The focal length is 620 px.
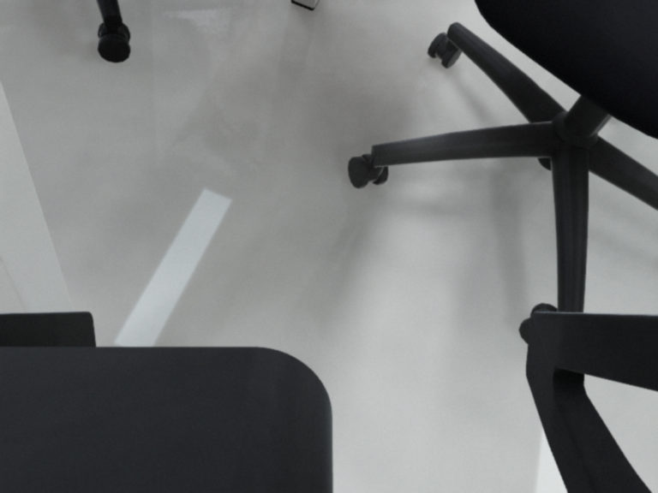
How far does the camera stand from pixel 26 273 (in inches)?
18.69

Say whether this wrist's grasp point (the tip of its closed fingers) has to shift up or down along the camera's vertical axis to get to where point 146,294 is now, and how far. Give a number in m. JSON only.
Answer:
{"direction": "down", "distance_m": 0.048}

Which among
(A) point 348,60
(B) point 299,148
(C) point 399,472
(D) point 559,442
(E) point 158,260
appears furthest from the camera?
(A) point 348,60

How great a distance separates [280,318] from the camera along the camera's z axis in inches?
34.97

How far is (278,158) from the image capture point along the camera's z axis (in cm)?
104.3

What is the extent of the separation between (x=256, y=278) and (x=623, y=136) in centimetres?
83.4

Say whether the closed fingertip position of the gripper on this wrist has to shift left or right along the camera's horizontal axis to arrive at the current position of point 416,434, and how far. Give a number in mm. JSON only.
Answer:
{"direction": "right", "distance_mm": 123}

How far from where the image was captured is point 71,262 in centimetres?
86.8

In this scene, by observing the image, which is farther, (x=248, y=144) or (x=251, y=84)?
(x=251, y=84)

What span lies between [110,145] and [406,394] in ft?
1.98

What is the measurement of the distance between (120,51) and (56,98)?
0.445ft

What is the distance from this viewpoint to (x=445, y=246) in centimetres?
101.9

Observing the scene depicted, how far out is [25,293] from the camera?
1.591 ft

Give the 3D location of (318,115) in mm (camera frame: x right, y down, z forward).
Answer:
(-19, -238, 1115)

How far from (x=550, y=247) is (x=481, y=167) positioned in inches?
7.56

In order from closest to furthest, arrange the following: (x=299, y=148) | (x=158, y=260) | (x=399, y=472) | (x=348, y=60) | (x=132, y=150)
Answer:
1. (x=399, y=472)
2. (x=158, y=260)
3. (x=132, y=150)
4. (x=299, y=148)
5. (x=348, y=60)

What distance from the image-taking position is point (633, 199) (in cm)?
116.8

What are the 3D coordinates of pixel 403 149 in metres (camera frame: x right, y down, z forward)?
(0.118, -0.153, 0.970)

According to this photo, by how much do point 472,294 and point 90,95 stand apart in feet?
2.33

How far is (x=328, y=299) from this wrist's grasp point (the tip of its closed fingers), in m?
0.80

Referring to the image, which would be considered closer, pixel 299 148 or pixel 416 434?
pixel 416 434

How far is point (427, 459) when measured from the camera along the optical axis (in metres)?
0.82

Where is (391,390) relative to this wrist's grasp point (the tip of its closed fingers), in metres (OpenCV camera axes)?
(0.091, 0.183, 0.738)

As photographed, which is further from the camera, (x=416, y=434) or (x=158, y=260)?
(x=158, y=260)

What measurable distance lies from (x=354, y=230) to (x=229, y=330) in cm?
26.7

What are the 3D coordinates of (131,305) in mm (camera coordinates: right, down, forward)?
(-273, 81, 853)

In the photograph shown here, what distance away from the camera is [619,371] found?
0.293 ft
